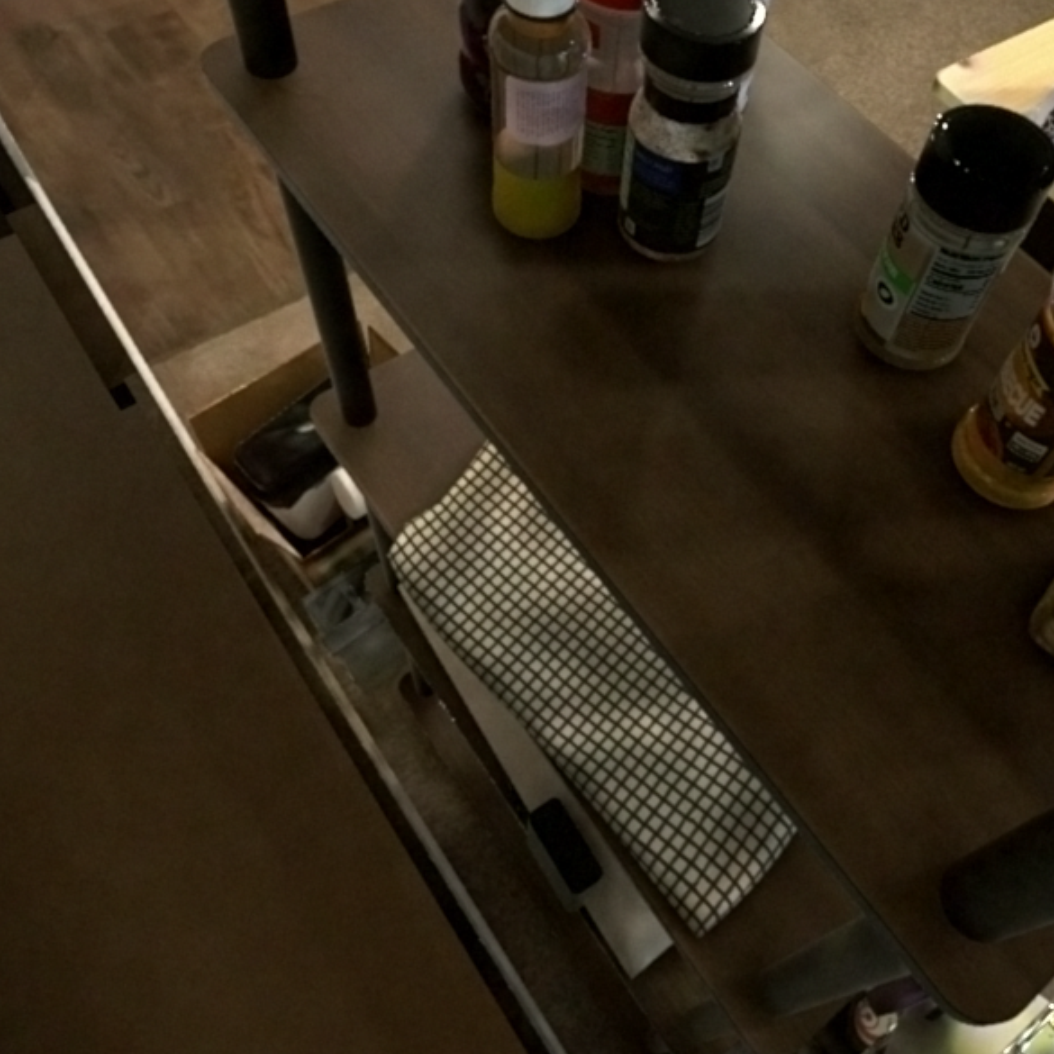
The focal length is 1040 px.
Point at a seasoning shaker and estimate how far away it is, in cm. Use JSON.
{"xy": [919, 316], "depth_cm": 47.3}
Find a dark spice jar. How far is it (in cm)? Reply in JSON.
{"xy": [683, 134], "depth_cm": 45.9}
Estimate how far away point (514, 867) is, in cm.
133.9
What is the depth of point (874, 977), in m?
0.464
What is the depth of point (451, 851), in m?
1.380
